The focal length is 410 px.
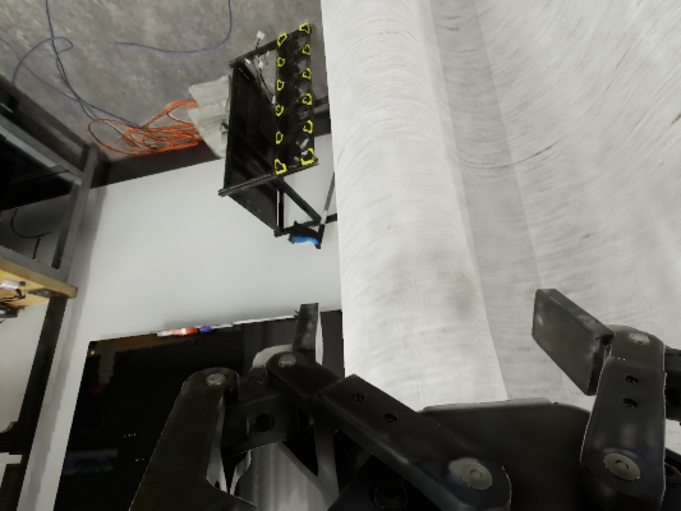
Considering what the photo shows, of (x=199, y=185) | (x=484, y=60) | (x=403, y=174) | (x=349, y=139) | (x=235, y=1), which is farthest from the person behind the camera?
(x=199, y=185)

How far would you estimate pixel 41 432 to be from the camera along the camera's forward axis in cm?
161.2

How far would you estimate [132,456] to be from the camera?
1418 millimetres

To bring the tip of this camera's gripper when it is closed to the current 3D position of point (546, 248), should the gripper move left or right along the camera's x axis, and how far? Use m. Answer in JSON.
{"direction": "right", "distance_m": 0.101}

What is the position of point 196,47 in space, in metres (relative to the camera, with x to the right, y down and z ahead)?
(-0.556, -0.803, 1.593)

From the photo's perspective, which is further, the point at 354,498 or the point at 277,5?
the point at 277,5

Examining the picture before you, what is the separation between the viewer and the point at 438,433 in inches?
3.02

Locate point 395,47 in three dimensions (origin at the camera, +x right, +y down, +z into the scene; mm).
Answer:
(32, -121, 239)

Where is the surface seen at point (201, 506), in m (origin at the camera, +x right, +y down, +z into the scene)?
(-0.023, 0.042, 0.070)

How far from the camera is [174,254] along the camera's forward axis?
5.886 feet

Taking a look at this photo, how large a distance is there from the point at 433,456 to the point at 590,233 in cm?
22.9

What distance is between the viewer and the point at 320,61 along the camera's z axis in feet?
5.48

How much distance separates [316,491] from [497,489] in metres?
1.31

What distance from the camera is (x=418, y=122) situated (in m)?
0.21

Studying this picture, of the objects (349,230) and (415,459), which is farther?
(349,230)

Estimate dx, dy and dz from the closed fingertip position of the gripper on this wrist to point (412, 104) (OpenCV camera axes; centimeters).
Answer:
(0.5, -10.3, 5.0)

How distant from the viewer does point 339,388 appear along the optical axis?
91 mm

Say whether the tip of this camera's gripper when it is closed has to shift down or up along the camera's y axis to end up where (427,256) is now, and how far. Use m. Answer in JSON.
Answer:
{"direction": "up", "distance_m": 0.021}

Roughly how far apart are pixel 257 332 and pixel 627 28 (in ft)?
4.51

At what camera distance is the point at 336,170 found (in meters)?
0.25

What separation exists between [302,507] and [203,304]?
32.37 inches

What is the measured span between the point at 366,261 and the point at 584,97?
19.2cm

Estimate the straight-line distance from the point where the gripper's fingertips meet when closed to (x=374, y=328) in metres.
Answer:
0.02

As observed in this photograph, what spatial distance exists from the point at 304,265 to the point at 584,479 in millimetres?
1524

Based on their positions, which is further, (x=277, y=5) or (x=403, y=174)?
(x=277, y=5)

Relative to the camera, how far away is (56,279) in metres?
1.72

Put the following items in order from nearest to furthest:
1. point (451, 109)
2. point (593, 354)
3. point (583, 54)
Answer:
point (593, 354) → point (583, 54) → point (451, 109)
